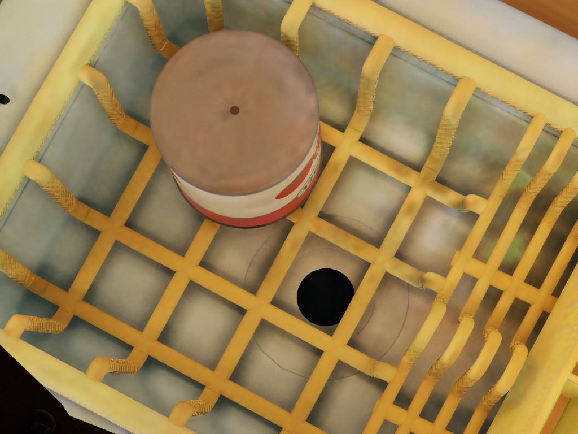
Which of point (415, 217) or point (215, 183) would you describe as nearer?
point (215, 183)

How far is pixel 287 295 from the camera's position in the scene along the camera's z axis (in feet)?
1.89

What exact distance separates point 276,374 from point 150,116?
0.10 metres

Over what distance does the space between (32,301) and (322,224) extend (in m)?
0.09

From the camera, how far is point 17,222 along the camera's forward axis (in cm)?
54.0

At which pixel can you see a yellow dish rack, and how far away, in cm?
(550, 364), 52.1 cm

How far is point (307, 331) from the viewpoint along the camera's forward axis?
565 millimetres

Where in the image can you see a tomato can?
(202, 126)

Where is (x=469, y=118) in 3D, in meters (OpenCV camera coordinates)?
(0.052, -0.028, 0.552)

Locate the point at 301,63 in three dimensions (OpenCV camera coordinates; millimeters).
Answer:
(3, -41, 517)

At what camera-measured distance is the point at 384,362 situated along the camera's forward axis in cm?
55.3

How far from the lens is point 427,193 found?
22.46 inches

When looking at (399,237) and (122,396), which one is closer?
(122,396)

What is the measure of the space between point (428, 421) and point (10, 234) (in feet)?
0.42

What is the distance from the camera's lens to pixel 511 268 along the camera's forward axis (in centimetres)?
57.4

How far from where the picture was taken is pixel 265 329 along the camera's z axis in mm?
574

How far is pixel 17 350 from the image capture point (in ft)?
1.69

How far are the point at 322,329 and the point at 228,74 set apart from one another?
0.313ft

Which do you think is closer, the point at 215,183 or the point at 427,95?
the point at 215,183
